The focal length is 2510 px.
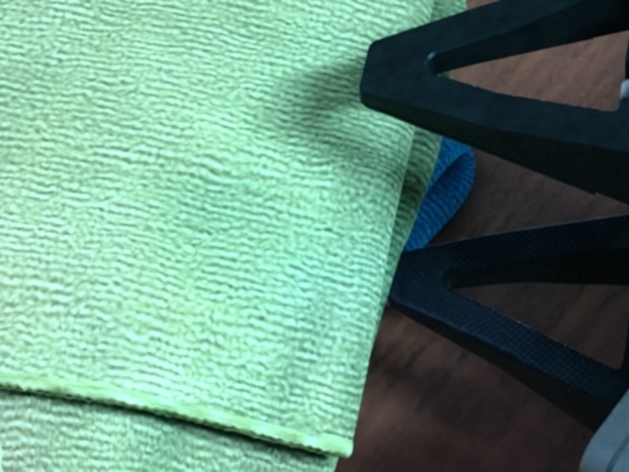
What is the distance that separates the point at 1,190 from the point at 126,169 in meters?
0.029

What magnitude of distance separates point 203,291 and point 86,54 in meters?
0.069

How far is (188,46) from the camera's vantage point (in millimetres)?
605

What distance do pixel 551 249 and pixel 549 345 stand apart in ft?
0.097

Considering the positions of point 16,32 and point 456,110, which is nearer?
point 456,110

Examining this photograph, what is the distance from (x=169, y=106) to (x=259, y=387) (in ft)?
0.241

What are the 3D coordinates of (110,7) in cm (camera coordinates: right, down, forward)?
(-5.0, -5.6, 60.8)

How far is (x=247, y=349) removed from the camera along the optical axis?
0.569 m

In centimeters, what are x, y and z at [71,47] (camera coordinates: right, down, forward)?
(-5.8, -4.5, 60.1)

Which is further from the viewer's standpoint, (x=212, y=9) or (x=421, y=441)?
(x=421, y=441)

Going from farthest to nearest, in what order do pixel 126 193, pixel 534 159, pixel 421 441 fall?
pixel 421 441 → pixel 126 193 → pixel 534 159

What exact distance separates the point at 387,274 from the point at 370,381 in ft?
0.286

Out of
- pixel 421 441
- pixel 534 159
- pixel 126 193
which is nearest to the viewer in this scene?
pixel 534 159

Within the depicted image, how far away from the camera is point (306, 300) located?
57.4cm

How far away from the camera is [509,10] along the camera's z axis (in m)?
0.564

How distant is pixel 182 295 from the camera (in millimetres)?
572

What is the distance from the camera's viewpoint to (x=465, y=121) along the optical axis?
1.796 feet

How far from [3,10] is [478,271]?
134mm

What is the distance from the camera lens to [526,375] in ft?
2.008

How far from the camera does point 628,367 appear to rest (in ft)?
1.988

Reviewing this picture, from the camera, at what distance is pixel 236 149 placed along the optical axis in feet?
1.935

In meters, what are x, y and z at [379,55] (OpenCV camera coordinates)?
(0.015, -0.041, 0.567)
